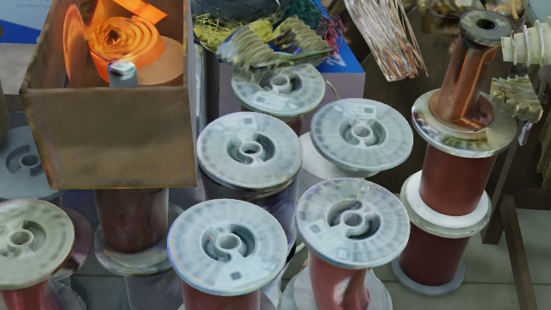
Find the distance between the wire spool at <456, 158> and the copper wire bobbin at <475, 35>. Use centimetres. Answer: 26 centimetres.
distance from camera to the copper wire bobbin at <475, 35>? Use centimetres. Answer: 143 centimetres.
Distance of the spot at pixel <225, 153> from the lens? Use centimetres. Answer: 146 centimetres.
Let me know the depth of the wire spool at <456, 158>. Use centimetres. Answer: 157 centimetres.
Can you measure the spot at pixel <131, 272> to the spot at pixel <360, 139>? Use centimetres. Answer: 51 centimetres.
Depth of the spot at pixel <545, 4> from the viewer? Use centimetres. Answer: 152 centimetres.
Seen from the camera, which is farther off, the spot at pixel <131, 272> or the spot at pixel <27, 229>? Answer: The spot at pixel <131, 272>.
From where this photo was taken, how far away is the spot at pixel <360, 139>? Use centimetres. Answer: 152 centimetres.
